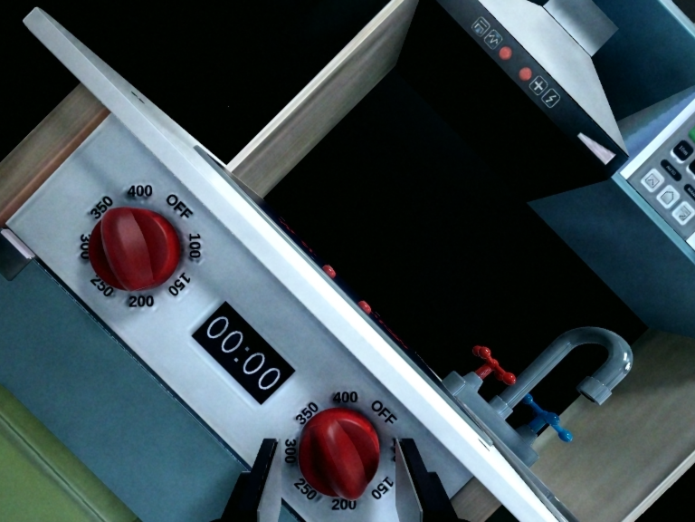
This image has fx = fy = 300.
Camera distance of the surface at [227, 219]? 12.5 cm
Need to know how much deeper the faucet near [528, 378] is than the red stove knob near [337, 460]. 22.2 cm
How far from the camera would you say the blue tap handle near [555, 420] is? 33.2 cm
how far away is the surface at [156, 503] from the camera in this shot 14.2 cm
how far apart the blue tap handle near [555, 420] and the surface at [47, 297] 44.2 cm
